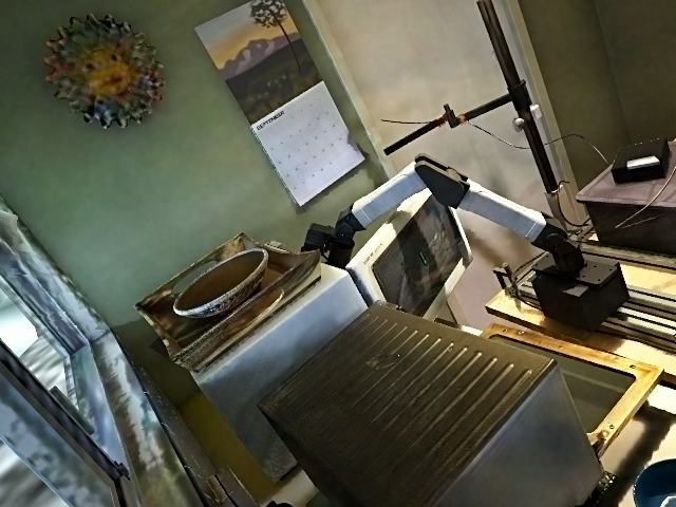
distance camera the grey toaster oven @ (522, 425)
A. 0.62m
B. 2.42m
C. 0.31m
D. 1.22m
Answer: A
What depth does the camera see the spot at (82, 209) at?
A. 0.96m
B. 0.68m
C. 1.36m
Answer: C
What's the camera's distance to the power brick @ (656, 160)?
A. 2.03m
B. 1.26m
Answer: B
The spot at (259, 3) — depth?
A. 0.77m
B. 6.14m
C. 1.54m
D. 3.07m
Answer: C
